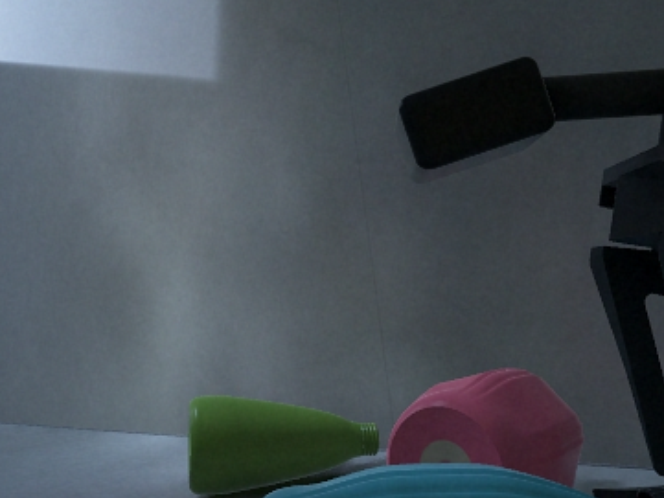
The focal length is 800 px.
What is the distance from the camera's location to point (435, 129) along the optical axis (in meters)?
0.228

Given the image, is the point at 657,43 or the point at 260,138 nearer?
the point at 657,43

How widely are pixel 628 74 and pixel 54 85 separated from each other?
0.916 meters

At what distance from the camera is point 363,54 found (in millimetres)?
647

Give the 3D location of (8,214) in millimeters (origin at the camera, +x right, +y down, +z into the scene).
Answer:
(-469, -51, 1147)

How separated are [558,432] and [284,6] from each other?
0.465 m

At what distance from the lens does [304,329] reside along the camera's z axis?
71.4 cm

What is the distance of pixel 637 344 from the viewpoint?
0.268m

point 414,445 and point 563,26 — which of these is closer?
point 414,445

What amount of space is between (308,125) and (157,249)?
270mm

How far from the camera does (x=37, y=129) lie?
1066mm

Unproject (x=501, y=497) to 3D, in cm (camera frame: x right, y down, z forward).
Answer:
(4.8, 7.1, 22.7)

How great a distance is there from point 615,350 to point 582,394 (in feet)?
0.129

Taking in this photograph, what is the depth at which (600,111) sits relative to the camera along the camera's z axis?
24.3cm

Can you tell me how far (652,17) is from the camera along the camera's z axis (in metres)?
0.485

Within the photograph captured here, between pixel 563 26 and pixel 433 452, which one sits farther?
pixel 563 26

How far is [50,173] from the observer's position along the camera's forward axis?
1.046 metres
